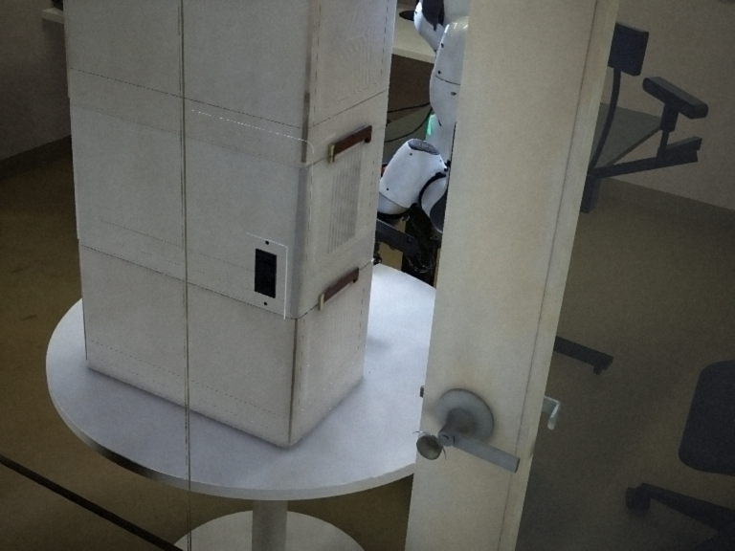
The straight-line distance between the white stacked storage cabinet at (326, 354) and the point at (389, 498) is 3.6 ft.
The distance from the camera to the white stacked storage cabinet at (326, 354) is 5.8 ft.
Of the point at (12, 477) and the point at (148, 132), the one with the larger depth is the point at (12, 477).
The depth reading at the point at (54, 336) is 6.6 ft.
